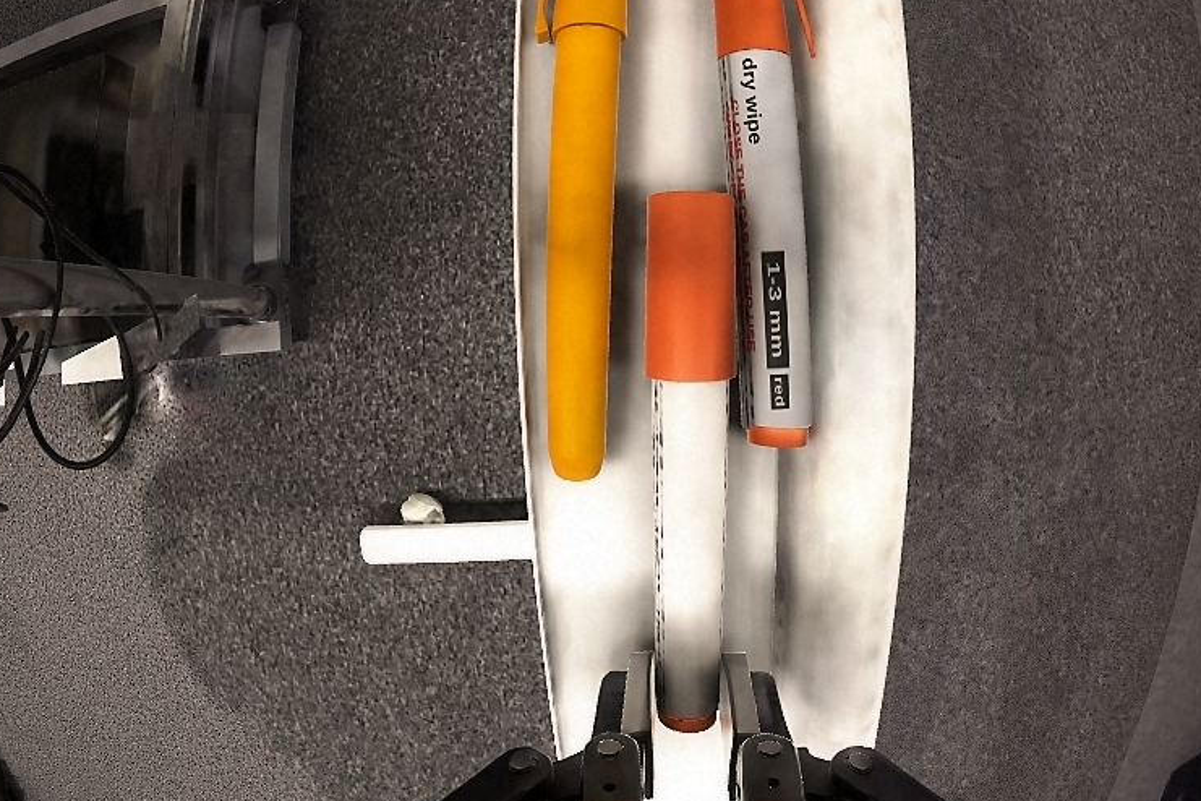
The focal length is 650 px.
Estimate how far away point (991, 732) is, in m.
1.217
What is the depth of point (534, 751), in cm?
12.1
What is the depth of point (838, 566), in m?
0.155
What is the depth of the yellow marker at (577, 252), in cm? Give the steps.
True span ≈ 1.4 cm
Opposite edges: (546, 251), (610, 254)
Span in pixels = sqrt((610 - 546)^2 + (254 - 251)^2) = 64 px
Distance = focal length * true span / span in pixels = 650 * 1.4 / 64 = 14.2 cm
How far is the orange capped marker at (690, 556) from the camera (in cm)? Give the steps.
True span ≈ 1.7 cm
Opposite edges: (653, 556), (724, 556)
Span in pixels = 724 - 653 = 71 px
Distance = focal length * true span / span in pixels = 650 * 1.7 / 71 = 15.6 cm
